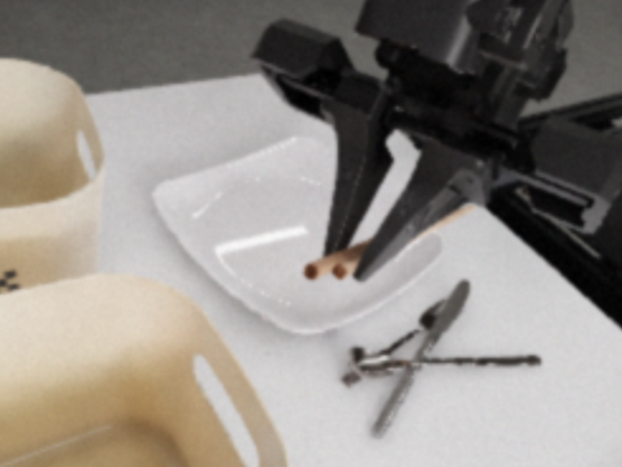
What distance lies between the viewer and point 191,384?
1.114 feet

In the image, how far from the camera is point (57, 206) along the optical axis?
1.160ft

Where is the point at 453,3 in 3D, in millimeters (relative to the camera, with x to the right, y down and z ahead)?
(50, -80, 227)

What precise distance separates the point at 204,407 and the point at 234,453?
0.037 meters

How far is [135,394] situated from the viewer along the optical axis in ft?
1.242

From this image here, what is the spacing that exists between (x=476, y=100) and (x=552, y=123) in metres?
0.035

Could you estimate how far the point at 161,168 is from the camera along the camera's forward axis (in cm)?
63.8

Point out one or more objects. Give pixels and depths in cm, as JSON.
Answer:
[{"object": "silver spoon", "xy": [371, 361], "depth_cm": 48.5}]

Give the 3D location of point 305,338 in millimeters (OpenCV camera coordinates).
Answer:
(-6, 94, 502)

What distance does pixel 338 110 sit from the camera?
291mm

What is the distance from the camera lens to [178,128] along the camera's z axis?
70.3 centimetres

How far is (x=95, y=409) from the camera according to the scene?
14.81 inches

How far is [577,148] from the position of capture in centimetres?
25.0
